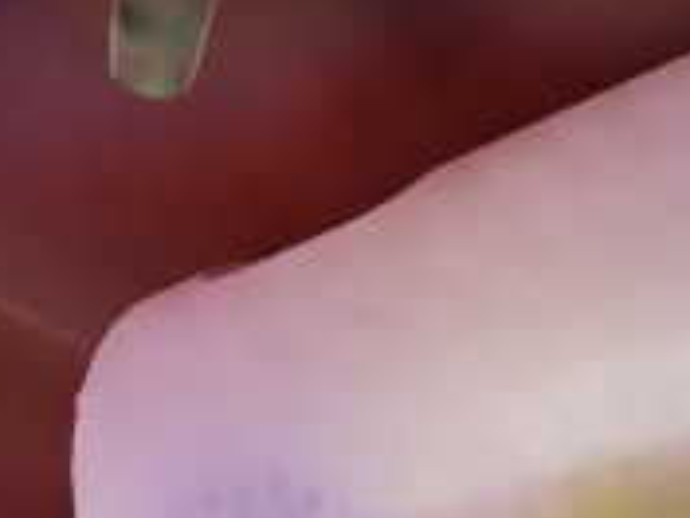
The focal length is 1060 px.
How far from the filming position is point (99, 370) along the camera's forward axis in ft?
0.218

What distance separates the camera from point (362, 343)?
0.054 meters

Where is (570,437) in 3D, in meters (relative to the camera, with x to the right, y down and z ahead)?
(0.010, 0.008, 0.048)

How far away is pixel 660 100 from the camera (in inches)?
2.05

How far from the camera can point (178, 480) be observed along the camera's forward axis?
0.058 m

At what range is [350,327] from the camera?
0.180 ft

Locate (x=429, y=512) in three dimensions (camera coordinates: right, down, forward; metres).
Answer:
(0.004, 0.012, 0.051)

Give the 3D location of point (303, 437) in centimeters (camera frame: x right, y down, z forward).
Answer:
(-0.2, 0.9, 5.5)

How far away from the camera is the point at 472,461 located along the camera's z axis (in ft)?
0.164

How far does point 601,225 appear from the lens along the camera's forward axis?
49mm

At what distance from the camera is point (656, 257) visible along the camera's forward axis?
0.153ft

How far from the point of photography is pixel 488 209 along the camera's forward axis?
54mm
